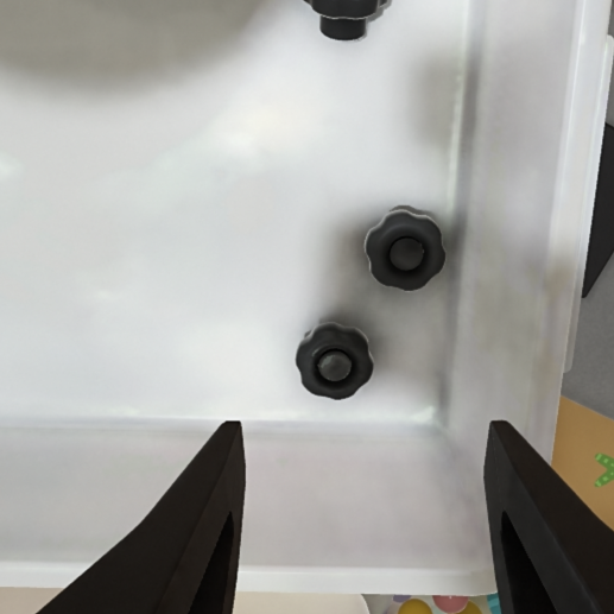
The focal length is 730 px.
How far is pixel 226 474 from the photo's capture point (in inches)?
4.49

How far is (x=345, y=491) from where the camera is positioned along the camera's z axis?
1.083ft

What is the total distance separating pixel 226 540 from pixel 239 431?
0.056 ft

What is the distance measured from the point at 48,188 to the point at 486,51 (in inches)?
7.91

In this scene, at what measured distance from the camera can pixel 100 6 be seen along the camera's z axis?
0.300 metres

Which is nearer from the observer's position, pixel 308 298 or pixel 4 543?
pixel 4 543

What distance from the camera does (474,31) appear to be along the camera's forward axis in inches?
11.72

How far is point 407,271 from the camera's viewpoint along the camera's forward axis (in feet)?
1.033

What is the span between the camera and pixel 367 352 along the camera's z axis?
1.071 ft

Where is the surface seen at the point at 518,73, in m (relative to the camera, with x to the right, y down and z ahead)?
(0.080, -0.089, 0.264)

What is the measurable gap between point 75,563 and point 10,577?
0.082 feet

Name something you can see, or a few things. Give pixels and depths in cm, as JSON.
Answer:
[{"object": "black knob", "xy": [341, 371], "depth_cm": 32.9}]

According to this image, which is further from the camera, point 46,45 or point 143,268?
point 143,268

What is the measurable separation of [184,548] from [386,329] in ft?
0.856

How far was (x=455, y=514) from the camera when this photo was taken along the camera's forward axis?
0.318 m

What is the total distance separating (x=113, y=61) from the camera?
0.308 metres

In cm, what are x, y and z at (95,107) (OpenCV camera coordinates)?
(-9.2, -8.8, 31.5)

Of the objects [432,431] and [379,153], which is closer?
[379,153]
